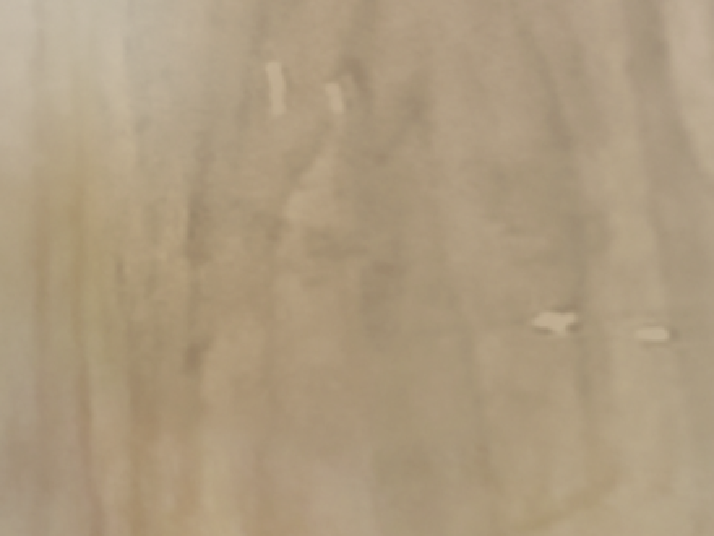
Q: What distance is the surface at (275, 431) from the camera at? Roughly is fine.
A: About 29 centimetres
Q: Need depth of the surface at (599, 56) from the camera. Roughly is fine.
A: About 32 centimetres
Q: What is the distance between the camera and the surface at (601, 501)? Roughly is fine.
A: About 28 centimetres
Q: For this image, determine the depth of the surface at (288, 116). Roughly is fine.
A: About 31 centimetres
